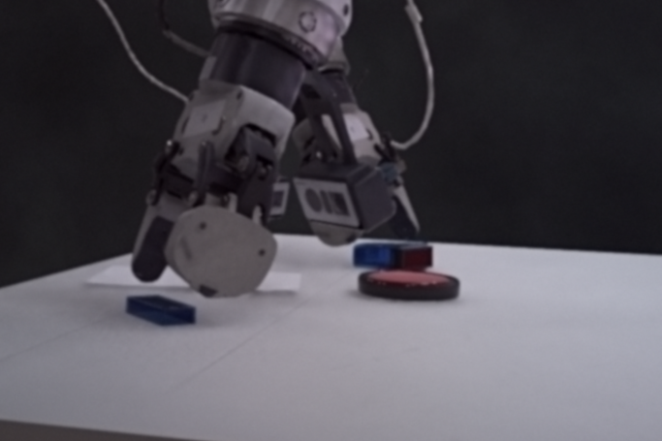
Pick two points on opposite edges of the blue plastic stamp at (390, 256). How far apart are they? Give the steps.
True size ≈ 6.6 cm
Opposite edges: (353, 256), (433, 256)
Apparent size = 433 - 353 = 80 px
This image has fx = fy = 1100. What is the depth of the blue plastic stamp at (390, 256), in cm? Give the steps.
Depth = focal length × true size / apparent size = 1100 × 6.6 / 80 = 90.8 cm
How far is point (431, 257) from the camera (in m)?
0.910
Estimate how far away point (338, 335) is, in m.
0.593
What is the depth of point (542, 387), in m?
0.484
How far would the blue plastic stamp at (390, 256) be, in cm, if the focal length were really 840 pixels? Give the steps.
Depth = focal length × true size / apparent size = 840 × 6.6 / 80 = 69.3 cm
